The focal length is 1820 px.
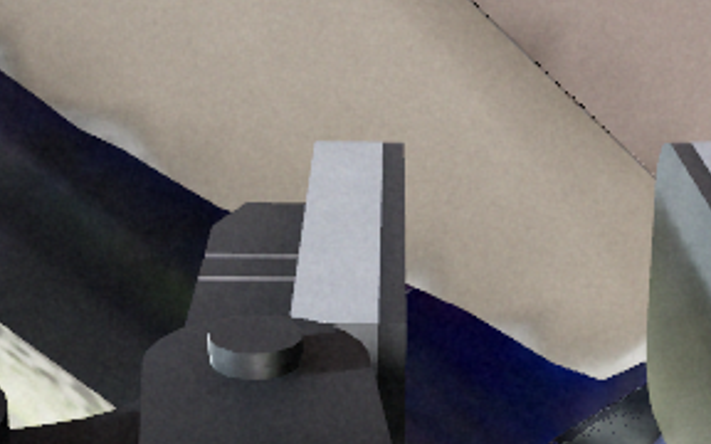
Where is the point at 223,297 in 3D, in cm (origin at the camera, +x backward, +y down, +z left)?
(-11.6, 0.5, 0.8)

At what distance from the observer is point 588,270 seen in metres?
0.373

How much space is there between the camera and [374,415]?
0.294 feet

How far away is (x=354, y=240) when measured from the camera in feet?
0.377

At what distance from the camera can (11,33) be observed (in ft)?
1.200

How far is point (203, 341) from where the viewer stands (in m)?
0.098

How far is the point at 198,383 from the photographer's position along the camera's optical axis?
93 millimetres

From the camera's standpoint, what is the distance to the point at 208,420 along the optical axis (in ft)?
0.292

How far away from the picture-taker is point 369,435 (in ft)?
0.287

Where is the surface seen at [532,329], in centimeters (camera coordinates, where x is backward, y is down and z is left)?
(-39.5, 2.3, -3.8)

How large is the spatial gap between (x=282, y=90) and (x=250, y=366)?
26.3 cm

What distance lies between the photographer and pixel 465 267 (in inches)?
15.12

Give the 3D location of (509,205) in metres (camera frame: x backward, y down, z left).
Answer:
(-0.364, -0.003, -0.031)
